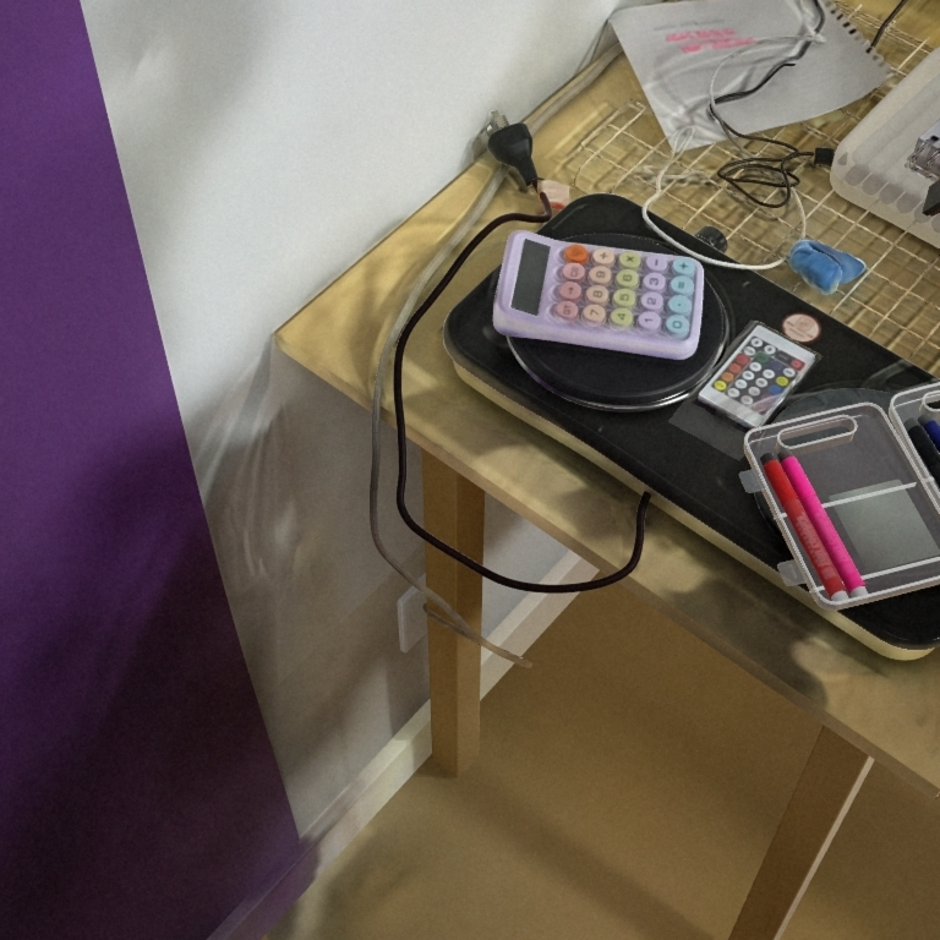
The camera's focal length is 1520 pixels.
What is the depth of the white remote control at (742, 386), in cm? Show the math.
Actual span: about 5.7 cm
Opposite edges: (716, 365), (777, 414)
Apparent span = sqrt((777 - 716)^2 + (414 - 365)^2) = 78 px
Depth = focal length * actual span / apparent span = 1520 * 5.7 / 78 = 111.1 cm
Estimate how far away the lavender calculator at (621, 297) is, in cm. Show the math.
Actual span: about 14.7 cm
Opposite edges: (498, 280), (702, 309)
Apparent span = sqrt((702 - 498)^2 + (309 - 280)^2) = 206 px
Depth = focal length * actual span / apparent span = 1520 * 14.7 / 206 = 108.5 cm
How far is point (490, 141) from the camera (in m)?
1.249
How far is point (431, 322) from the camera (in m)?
1.178
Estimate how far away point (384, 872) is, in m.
1.935
